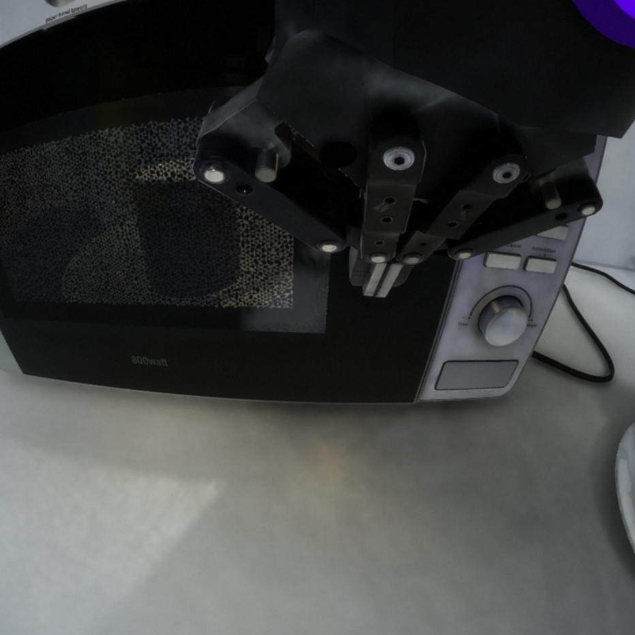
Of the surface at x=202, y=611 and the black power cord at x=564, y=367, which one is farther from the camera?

black power cord at x=564, y=367

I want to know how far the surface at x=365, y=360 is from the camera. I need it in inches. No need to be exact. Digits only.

8

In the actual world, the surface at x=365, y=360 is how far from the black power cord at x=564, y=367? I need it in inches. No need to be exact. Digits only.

9

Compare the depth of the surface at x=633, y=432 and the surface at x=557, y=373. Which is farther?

surface at x=557, y=373

